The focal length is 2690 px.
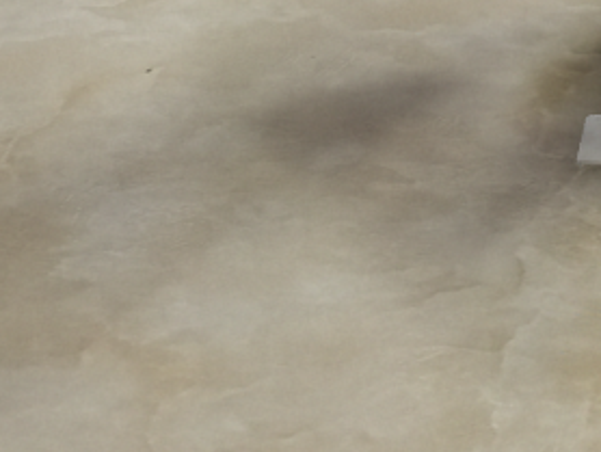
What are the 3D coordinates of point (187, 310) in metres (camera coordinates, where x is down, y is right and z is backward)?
(0.020, -0.027, -0.644)

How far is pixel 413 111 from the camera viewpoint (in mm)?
735

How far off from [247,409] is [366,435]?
29 mm

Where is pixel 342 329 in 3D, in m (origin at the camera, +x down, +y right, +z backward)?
(0.024, 0.010, -0.632)

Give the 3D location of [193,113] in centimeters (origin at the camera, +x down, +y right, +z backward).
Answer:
(-3.1, -2.9, -74.1)

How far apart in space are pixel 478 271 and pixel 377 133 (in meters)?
0.083

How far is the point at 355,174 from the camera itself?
2.308 feet

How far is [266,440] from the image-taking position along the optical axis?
592 millimetres

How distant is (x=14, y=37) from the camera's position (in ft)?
2.600

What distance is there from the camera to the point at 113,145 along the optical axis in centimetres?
72.5

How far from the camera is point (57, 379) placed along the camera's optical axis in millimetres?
619

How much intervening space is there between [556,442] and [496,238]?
0.095 m

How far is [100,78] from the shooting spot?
0.764 meters

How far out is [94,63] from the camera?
2.537 ft

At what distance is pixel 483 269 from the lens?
65.5cm
